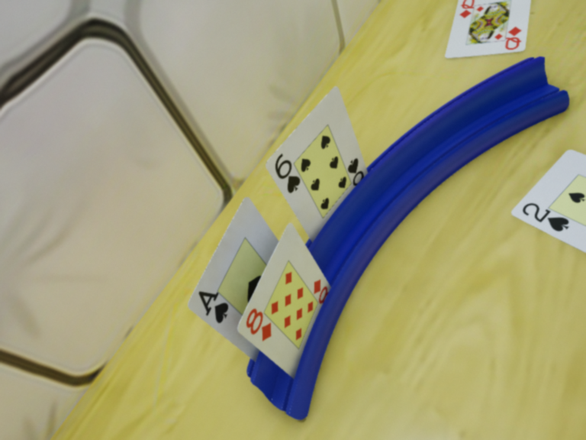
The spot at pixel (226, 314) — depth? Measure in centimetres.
23.4
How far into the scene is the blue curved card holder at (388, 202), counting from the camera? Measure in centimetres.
32.3
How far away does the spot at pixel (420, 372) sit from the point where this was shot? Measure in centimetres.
26.2
